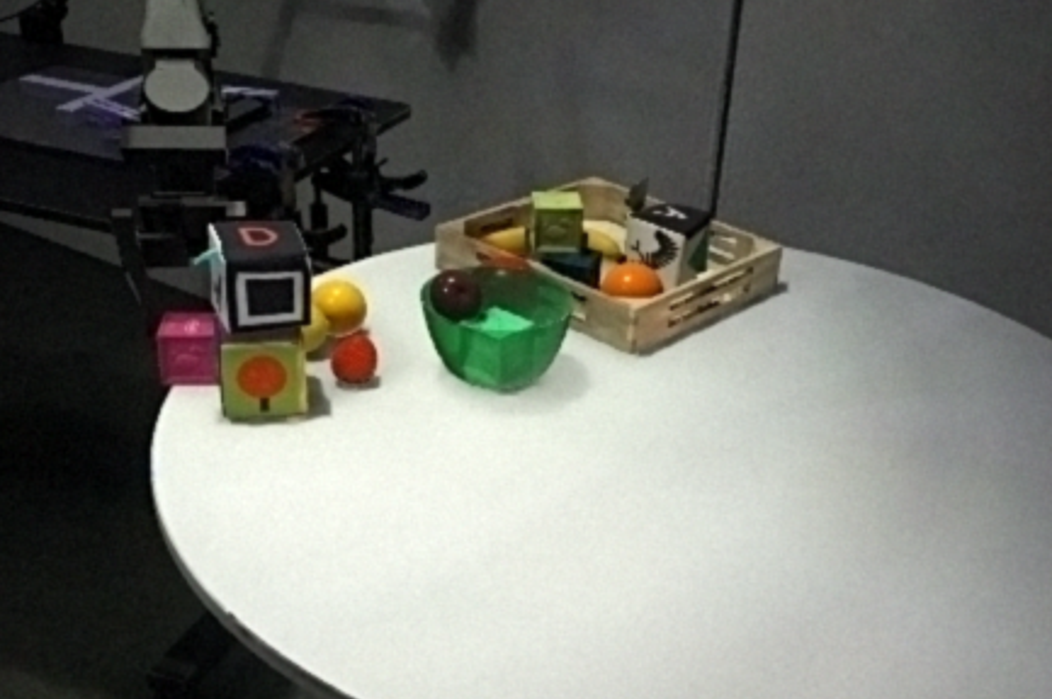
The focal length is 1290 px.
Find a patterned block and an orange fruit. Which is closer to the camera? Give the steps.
Patterned block: at (273, 367), depth ≈ 117.3 cm
Orange fruit: at (649, 282), depth ≈ 138.3 cm
Compare the depths: 117.3 < 138.3
Closer to the camera: patterned block
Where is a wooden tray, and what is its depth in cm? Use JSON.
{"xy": [759, 263], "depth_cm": 150.7}
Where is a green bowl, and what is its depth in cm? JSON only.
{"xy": [533, 294], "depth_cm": 133.7}
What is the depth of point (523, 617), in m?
0.983
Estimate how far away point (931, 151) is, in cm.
202.9
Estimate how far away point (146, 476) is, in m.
2.423
